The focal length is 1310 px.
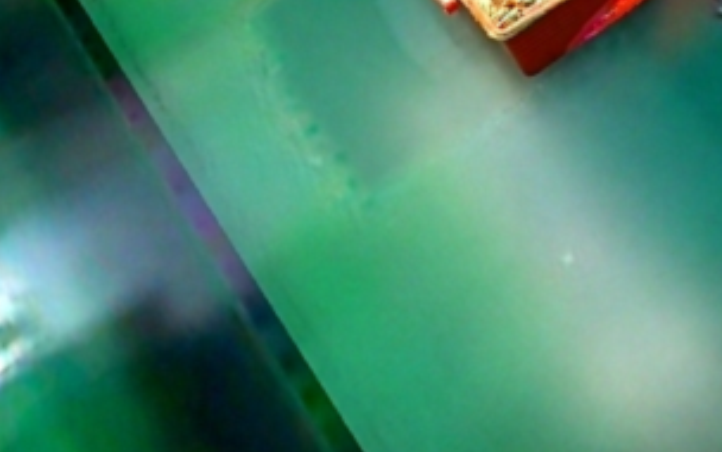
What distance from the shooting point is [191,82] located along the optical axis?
746mm

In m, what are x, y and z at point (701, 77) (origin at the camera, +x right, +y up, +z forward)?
(0.172, 0.075, 0.661)

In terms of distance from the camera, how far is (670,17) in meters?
0.68

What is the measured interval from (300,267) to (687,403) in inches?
8.22

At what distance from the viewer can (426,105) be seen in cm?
70.0

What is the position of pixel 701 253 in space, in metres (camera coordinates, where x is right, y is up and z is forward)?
(0.165, -0.013, 0.637)

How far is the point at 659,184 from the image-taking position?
0.65 meters

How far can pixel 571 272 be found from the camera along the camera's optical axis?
652 millimetres

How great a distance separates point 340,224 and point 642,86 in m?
0.17

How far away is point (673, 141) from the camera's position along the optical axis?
0.66m

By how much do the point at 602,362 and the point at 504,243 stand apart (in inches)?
3.05

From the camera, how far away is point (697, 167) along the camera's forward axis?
2.129ft

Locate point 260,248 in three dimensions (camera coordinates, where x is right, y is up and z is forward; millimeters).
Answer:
(-54, -12, 704)

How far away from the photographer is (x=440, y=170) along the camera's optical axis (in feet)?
2.25

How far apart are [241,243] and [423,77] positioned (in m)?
0.13

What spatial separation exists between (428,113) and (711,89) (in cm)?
14.5

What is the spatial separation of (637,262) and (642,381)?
0.191ft

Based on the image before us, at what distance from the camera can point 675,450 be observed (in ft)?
2.02
